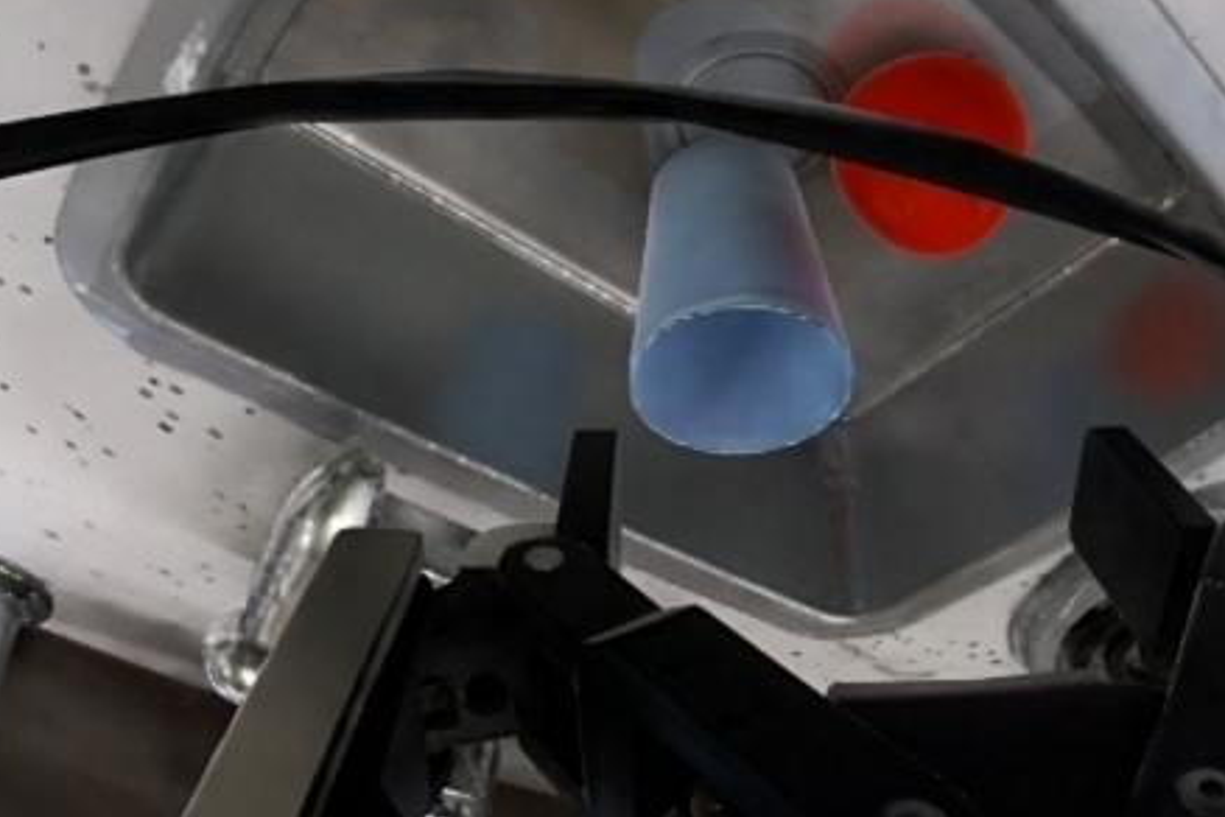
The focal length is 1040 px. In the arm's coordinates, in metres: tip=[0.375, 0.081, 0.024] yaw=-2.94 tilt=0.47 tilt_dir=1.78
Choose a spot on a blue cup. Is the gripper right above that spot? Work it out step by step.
Blue cup: pixel (703, 342)
Where the gripper would land: (787, 92)
Gap right in the picture ≈ -0.021 m
Gap up in the picture ≈ -0.051 m
Picture right, in the arm's axes = (cos(yaw), sin(yaw)) = (cos(-2.94), sin(-2.94)) = (-0.980, -0.200)
Picture up, in the arm's axes = (-sin(yaw), cos(yaw)) = (0.200, -0.980)
Move = gap right * picture right + gap up * picture up = -0.021 * (-0.980, -0.200) + (-0.051) * (0.200, -0.980) = (0.010, 0.054) m
New position = tip + move = (0.375, 0.081) + (0.010, 0.054) = (0.385, 0.135) m
Distance to move = sqrt(0.010^2 + 0.054^2) = 0.055 m
Lined up (within 0.02 m)? 0.055 >= 0.02, so no
